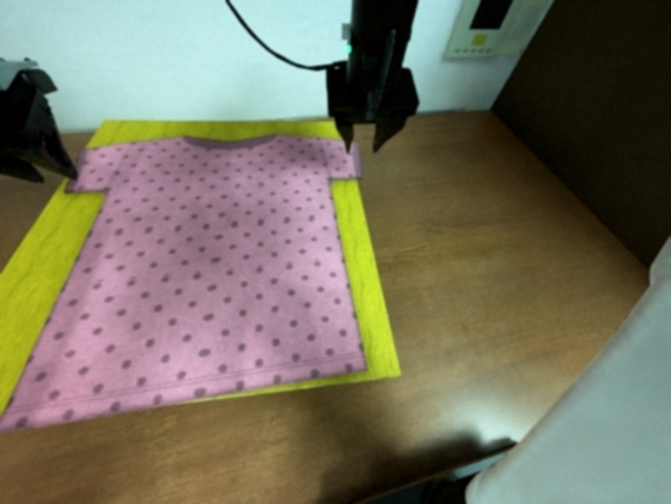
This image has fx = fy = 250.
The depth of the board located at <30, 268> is 0.295m.
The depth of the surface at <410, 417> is 0.312m.
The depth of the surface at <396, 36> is 0.212m.
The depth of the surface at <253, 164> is 0.415m.
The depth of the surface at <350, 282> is 0.316m.
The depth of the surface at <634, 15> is 0.436m.
